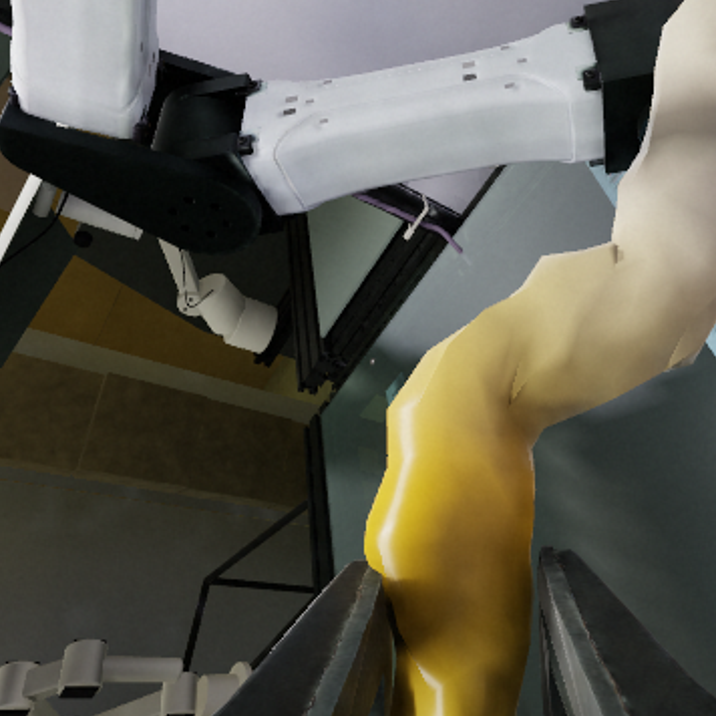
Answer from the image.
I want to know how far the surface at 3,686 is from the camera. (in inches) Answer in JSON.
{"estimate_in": 31.3}
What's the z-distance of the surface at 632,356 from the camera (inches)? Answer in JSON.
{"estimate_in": 3.5}
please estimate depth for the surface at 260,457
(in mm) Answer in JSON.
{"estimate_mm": 1827}
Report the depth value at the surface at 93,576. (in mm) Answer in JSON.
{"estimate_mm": 1867}
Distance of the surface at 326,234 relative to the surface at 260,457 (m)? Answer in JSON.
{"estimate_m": 0.839}
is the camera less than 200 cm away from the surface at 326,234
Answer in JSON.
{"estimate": true}
